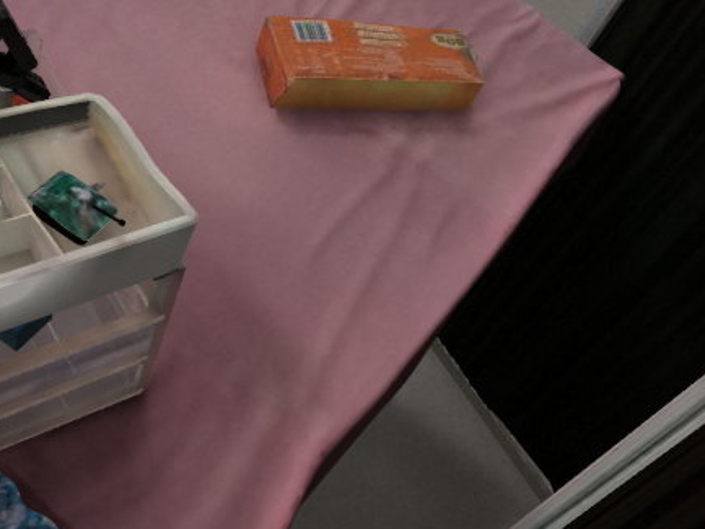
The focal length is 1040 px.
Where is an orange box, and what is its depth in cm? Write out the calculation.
Location: (337, 62)
Edge pixels: (259, 62), (475, 64)
Size in pixels = sqrt((475 - 259)^2 + (64 - 62)^2) = 216 px
True size ≈ 23.8 cm
Distance = focal length * true size / size in pixels = 1040 * 23.8 / 216 = 114.6 cm
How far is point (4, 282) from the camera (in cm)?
60.3
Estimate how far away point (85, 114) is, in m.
0.749
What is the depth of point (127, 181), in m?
0.731
